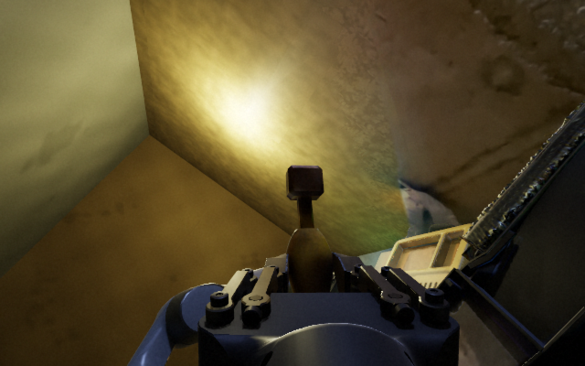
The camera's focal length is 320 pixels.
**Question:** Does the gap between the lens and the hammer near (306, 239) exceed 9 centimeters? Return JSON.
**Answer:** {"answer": true}

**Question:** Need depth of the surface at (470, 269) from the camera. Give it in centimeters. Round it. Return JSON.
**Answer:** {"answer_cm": 34}

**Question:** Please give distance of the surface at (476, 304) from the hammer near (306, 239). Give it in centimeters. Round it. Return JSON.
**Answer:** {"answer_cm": 21}

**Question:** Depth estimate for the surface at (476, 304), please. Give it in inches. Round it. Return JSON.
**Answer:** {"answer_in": 12}

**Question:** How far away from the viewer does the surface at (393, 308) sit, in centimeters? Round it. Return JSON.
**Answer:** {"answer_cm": 11}

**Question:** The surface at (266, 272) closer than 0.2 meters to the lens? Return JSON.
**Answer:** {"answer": true}

